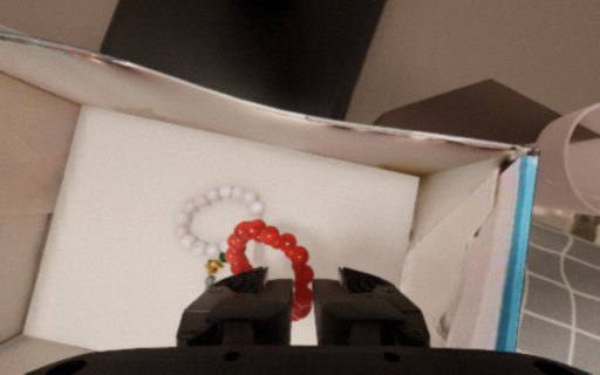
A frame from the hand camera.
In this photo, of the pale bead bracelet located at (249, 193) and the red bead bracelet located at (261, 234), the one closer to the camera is the red bead bracelet.
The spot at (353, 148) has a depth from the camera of 18.8 cm.
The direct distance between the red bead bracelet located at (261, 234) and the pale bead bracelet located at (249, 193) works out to 8.5 cm.
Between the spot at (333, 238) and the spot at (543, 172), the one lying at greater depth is the spot at (543, 172).
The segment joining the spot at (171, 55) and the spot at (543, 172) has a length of 88.8 cm.
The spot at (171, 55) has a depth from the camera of 54.9 cm.
